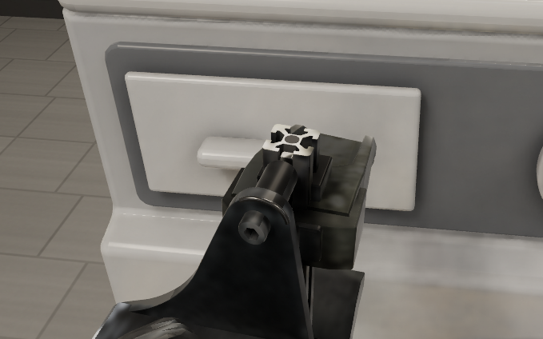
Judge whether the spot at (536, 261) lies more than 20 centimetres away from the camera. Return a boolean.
True
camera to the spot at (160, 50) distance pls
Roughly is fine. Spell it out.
Twenty-four centimetres
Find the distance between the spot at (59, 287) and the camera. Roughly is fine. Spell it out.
Two hundred four centimetres
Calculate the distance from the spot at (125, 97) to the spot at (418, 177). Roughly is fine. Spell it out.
Ten centimetres
